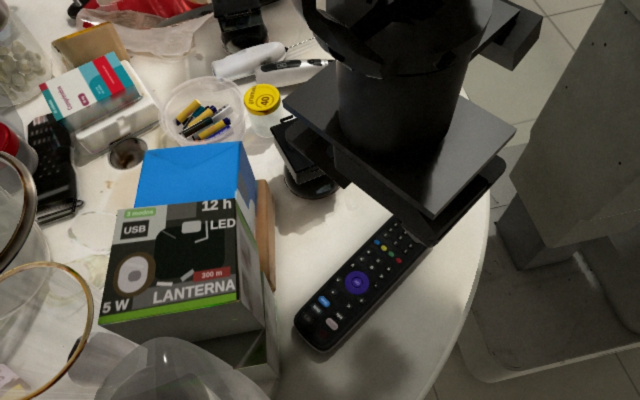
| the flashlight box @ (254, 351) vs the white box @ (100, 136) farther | white box |
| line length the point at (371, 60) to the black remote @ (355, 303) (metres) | 0.293 |
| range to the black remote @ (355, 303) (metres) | 0.397 |
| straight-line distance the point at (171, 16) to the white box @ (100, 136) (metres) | 0.233 |
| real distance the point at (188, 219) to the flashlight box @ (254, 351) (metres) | 0.113 |
